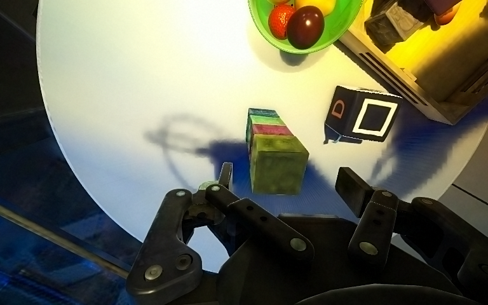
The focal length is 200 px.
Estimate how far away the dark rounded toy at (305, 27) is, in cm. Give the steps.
Real size ≈ 5.1 cm
Endpoints: (292, 14), (318, 40)
Apparent size = √((318 − 292)² + (40 − 14)²) = 37 px
Distance from the camera = focal length × real size / apparent size = 200 × 5.1 / 37 = 27.6 cm
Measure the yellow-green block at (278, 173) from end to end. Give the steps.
Real size ≈ 7.4 cm
Endpoints: (278, 195), (280, 135)
Apparent size = √((280 − 278)² + (195 − 135)²) = 60 px
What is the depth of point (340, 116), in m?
0.34
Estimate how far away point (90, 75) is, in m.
0.37
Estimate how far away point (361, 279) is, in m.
0.07
